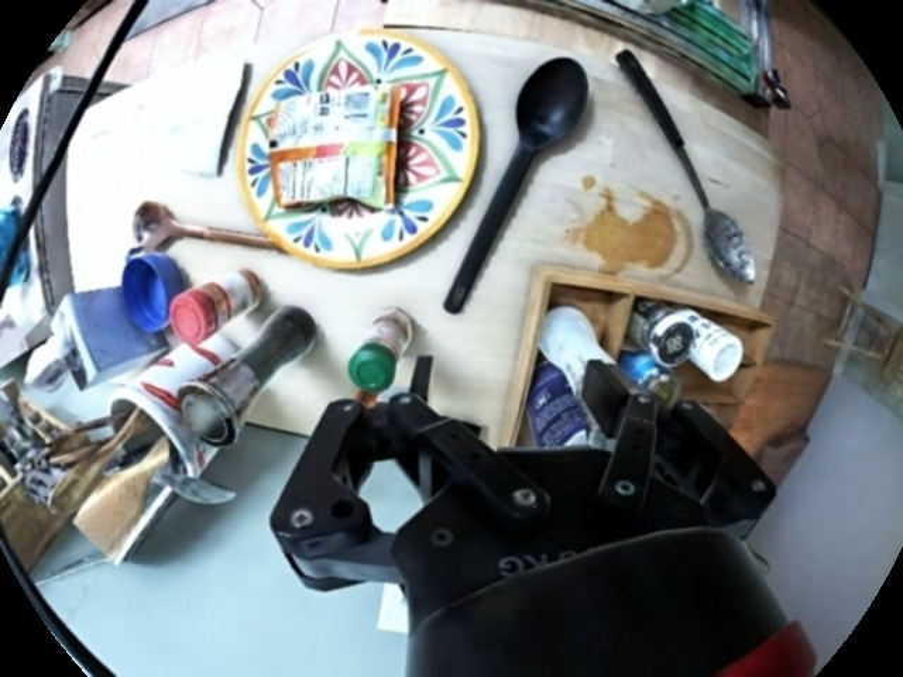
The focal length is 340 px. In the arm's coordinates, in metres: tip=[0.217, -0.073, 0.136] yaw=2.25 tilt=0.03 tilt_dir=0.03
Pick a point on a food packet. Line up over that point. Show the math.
Food packet: at (305, 140)
Where the gripper would land: (481, 275)
Offset right in the picture: about -0.181 m
Offset up in the picture: about 0.147 m
Picture right, in the arm's axes = (cos(yaw), sin(yaw)) = (cos(2.25), sin(2.25)) = (-0.628, 0.778)
Picture up, in the arm's axes = (-sin(yaw), cos(yaw)) = (-0.778, -0.628)
Move = offset right * picture right + offset up * picture up = -0.181 * (-0.628, 0.778) + 0.147 * (-0.778, -0.628) = (-0.001, -0.233) m
Target = tip + move = (0.217, -0.073) + (-0.001, -0.233) = (0.216, -0.306) m
Length of the move = sqrt((-0.001)^2 + (-0.233)^2) = 0.233 m
Already lined up (within 0.02 m)? 0.233 >= 0.02, so no
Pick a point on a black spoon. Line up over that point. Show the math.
Black spoon: at (541, 96)
Where the gripper would land: (481, 275)
Offset right in the picture: about 0.053 m
Offset up in the picture: about 0.199 m
Picture right, in the arm's axes = (cos(yaw), sin(yaw)) = (cos(2.25), sin(2.25)) = (-0.628, 0.778)
Picture up, in the arm's axes = (-sin(yaw), cos(yaw)) = (-0.778, -0.628)
Move = offset right * picture right + offset up * picture up = 0.053 * (-0.628, 0.778) + 0.199 * (-0.778, -0.628) = (-0.188, -0.084) m
Target = tip + move = (0.217, -0.073) + (-0.188, -0.084) = (0.029, -0.157) m
Length of the move = sqrt((-0.188)^2 + (-0.084)^2) = 0.206 m
Already lined up (within 0.02 m)? 0.206 >= 0.02, so no
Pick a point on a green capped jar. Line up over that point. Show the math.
Green capped jar: at (394, 323)
Where the gripper would land: (481, 275)
Offset right in the picture: about -0.089 m
Offset up in the picture: about -0.041 m
Picture right, in the arm's axes = (cos(yaw), sin(yaw)) = (cos(2.25), sin(2.25)) = (-0.628, 0.778)
Picture up, in the arm's axes = (-sin(yaw), cos(yaw)) = (-0.778, -0.628)
Move = offset right * picture right + offset up * picture up = -0.089 * (-0.628, 0.778) + (-0.041) * (-0.778, -0.628) = (0.088, -0.043) m
Target = tip + move = (0.217, -0.073) + (0.088, -0.043) = (0.305, -0.116) m
Length of the move = sqrt(0.088^2 + (-0.043)^2) = 0.098 m
Already lined up (within 0.02 m)? 0.098 >= 0.02, so no
